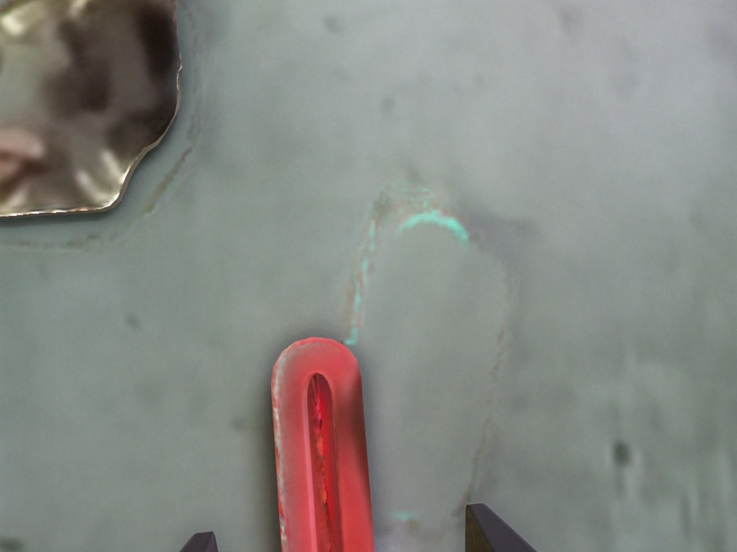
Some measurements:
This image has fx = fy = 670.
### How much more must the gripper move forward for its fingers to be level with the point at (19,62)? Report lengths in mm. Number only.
72

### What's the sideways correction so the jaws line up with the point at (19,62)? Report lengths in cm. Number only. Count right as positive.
-6.3

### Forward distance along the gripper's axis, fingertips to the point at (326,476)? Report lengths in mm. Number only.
27

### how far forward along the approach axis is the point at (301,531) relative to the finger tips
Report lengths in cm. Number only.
1.3

